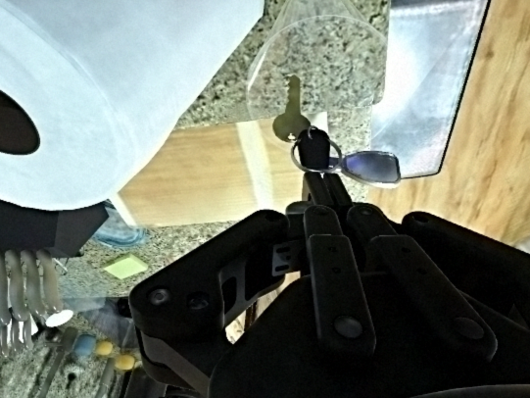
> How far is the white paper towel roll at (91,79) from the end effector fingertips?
Approx. 115 millimetres
